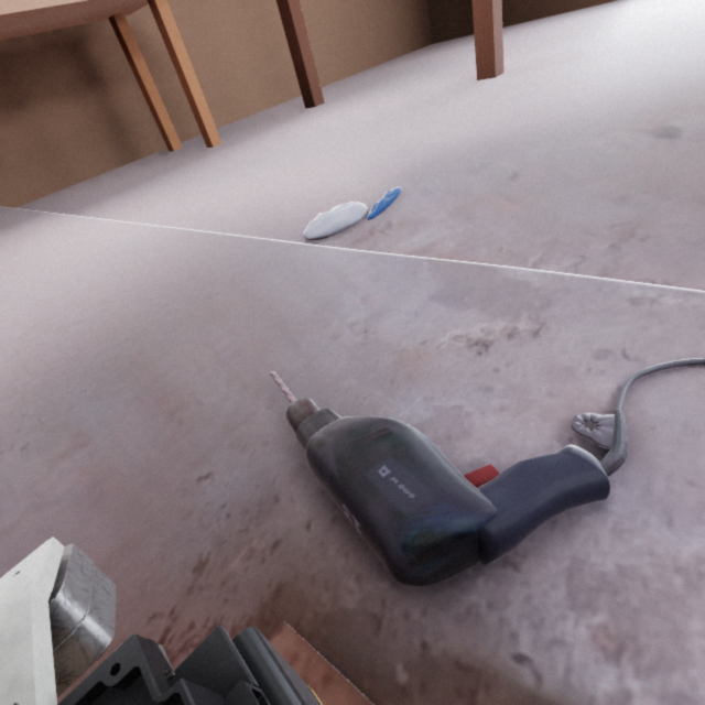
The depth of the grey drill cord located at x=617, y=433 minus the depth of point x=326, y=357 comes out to -21 cm.
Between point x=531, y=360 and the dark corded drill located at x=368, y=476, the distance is 24 cm.
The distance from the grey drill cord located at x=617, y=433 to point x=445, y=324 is 25 cm.
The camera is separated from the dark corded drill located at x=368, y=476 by 32 cm.
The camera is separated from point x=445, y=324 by 56 cm.
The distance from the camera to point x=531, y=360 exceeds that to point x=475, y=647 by 19 cm.
